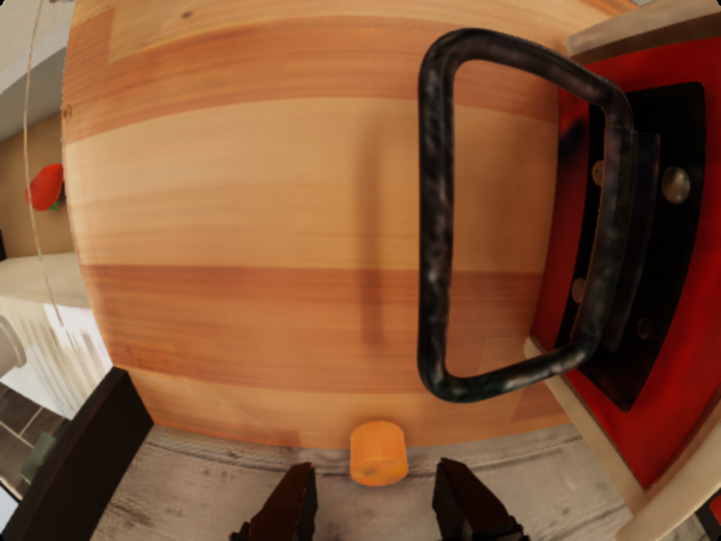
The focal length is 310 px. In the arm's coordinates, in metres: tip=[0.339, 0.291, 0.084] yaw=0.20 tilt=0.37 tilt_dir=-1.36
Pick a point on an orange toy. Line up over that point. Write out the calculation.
Orange toy: at (378, 448)
Where the gripper would land: (374, 465)
Error right in the image ~ 0.002 m
Error up in the image ~ 0.005 m
Image right, in the arm's axes = (cos(yaw), sin(yaw)) = (cos(0.20), sin(0.20)) = (0.980, 0.199)
Image up, in the arm's axes = (-sin(yaw), cos(yaw)) = (-0.199, 0.980)
Move = error right * image right + error up * image up = 0.002 * (0.980, 0.199) + 0.005 * (-0.199, 0.980) = (0.001, 0.005) m
Target = tip + move = (0.339, 0.291) + (0.001, 0.005) = (0.340, 0.296) m
Length of the move = sqrt(0.001**2 + 0.005**2) = 0.005 m
Lined up already (within 0.02 m)? 0.005 < 0.02, so yes
